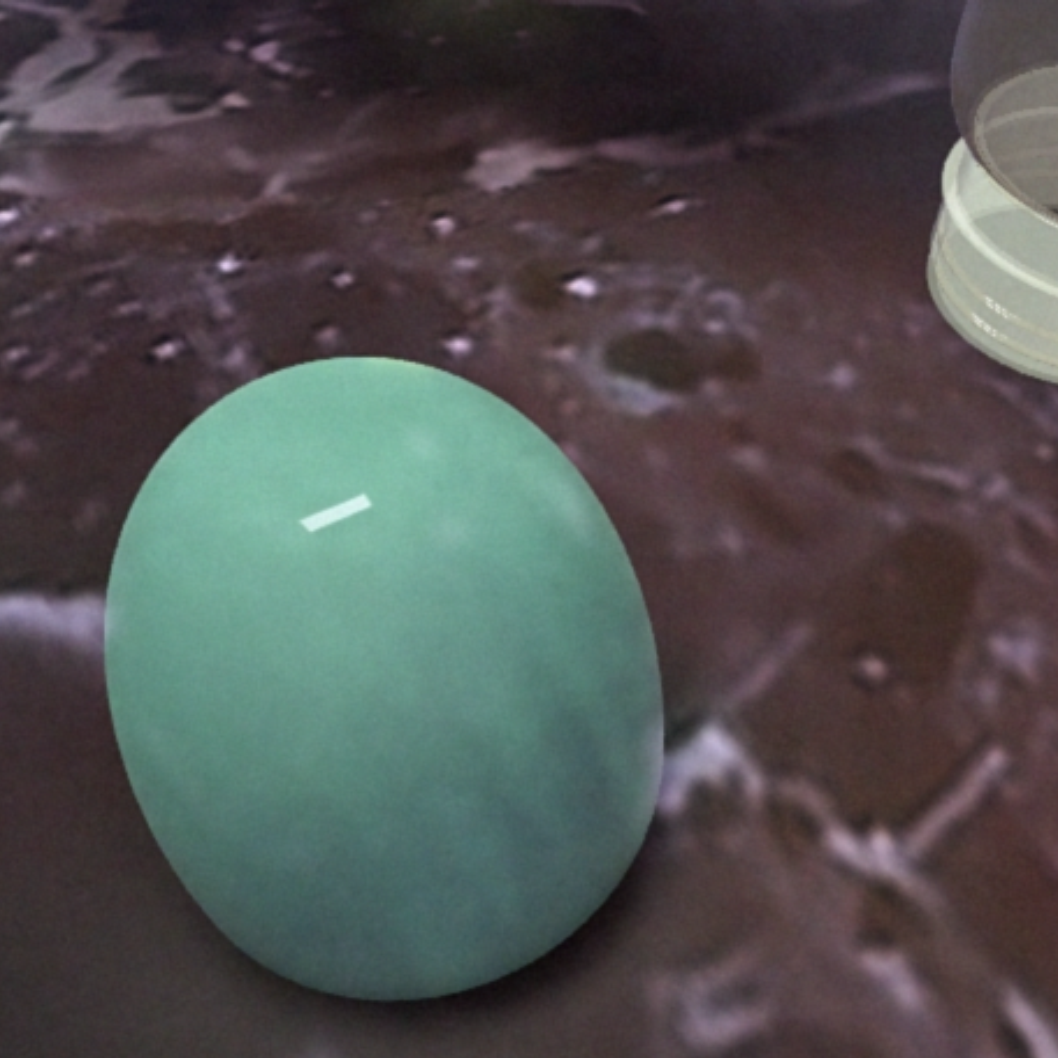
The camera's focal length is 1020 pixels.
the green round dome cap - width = 4.9 centimeters
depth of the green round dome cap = 8.2 centimeters
